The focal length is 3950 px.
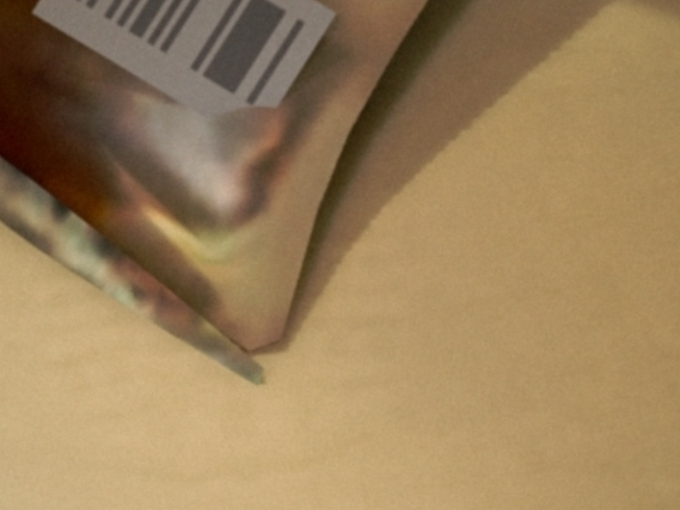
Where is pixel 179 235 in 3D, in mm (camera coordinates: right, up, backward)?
(-22, 3, -550)

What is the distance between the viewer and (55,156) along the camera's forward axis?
0.561 m

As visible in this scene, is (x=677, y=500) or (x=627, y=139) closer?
(x=677, y=500)

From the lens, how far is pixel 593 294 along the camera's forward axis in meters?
0.546

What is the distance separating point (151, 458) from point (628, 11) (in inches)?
4.19

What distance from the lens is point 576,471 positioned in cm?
52.6

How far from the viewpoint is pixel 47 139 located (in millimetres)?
562

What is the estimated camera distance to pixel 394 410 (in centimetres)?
53.4

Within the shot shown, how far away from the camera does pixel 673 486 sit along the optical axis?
0.523 metres

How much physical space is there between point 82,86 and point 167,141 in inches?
0.64

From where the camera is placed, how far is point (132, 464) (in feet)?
1.737

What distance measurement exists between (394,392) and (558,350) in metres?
0.023

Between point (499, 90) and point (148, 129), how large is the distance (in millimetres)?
53

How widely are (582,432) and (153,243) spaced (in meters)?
0.067

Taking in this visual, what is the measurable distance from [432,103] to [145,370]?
63mm

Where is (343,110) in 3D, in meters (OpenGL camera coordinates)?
(0.000, 0.020, -0.556)

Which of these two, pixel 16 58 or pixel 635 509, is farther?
pixel 16 58

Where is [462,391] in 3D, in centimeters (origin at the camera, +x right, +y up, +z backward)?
(1.7, -1.8, -53.6)

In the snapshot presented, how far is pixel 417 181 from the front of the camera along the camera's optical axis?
0.562 meters

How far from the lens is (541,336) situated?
541mm
